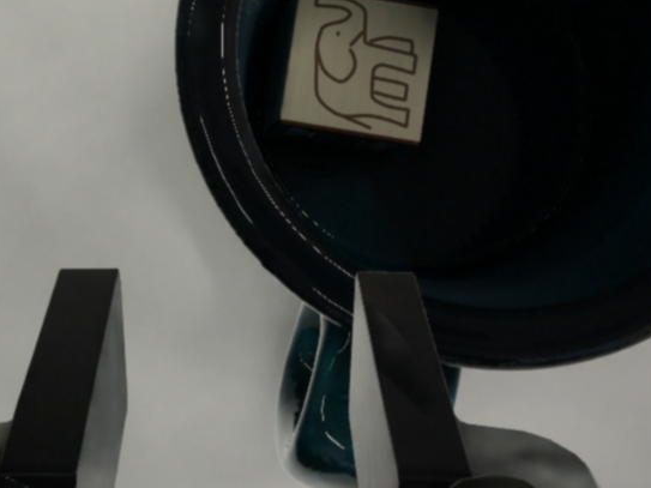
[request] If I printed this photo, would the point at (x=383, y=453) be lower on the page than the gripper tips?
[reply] Yes.
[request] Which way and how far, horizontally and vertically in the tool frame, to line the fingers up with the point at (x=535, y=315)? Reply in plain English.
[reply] The sideways and vertical offset from the gripper's axis to the point at (x=535, y=315) is 1.8 inches right and 0.7 inches down.
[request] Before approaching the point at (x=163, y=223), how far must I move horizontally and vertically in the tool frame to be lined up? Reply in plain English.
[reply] To line the gripper up with the point at (x=163, y=223) in its own frame, it should move 0.7 inches left and 2.0 inches down.
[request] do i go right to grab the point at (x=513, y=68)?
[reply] Yes
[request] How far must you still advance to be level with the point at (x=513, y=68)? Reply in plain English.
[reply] In the gripper's forward direction, the gap from the tips to the point at (x=513, y=68) measures 4.9 inches.
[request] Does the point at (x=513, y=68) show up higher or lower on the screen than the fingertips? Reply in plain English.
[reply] In the picture, the point at (x=513, y=68) appears higher than the fingertips.
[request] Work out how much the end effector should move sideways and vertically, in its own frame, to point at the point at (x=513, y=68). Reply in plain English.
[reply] In the gripper frame, pointing the fingers straight at the point at (x=513, y=68) calls for a shift of 2.5 inches right and 0.4 inches down.
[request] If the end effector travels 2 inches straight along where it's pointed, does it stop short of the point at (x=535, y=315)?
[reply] No
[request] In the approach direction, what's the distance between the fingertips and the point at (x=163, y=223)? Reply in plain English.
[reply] The along-axis distance from the fingertips to the point at (x=163, y=223) works out to 4.8 inches.
